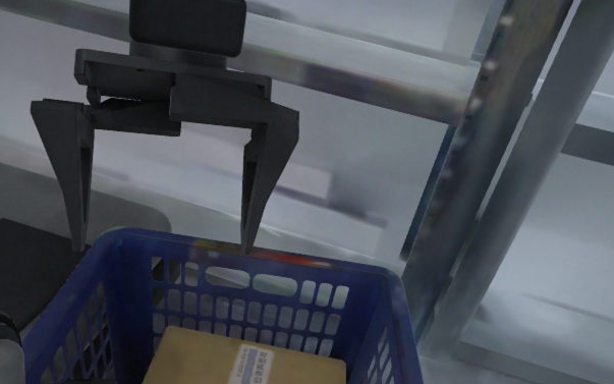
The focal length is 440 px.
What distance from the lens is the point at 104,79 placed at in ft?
0.80

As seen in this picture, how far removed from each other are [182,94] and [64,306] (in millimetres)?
277

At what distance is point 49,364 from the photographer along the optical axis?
377mm

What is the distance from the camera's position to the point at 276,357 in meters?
0.52

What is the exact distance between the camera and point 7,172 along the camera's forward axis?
670 millimetres

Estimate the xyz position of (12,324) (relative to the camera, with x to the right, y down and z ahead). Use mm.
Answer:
(-173, 78, 255)

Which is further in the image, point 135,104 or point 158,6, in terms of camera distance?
point 135,104

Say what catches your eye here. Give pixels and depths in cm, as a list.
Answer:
- blue plastic crate (370, 312): 53.8 cm

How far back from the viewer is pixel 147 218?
25.11 inches

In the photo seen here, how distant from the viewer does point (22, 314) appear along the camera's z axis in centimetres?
45.9

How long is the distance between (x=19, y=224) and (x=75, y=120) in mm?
451

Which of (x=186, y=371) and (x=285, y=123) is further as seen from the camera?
(x=186, y=371)

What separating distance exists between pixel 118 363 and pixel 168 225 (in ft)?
0.66

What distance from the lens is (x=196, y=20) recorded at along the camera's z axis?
0.16m

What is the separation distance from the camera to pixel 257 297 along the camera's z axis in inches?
21.00

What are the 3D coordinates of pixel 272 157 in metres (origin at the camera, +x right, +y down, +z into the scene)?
(-0.020, -0.020, 0.247)

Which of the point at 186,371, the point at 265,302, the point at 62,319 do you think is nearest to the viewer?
the point at 62,319

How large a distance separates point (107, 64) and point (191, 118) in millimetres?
49
